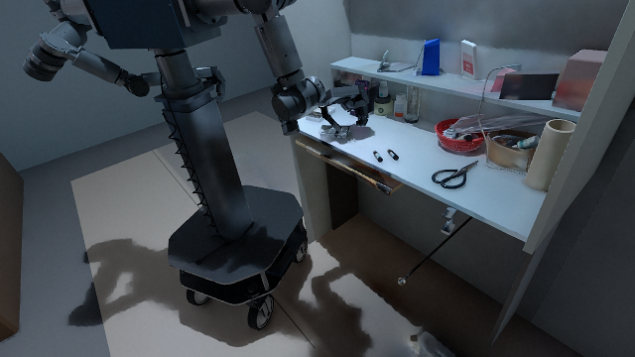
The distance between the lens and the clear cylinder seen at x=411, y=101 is 1.2 metres.
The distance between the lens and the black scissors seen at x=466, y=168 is 1.0 metres.
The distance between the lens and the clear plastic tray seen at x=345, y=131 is 1.3 metres.
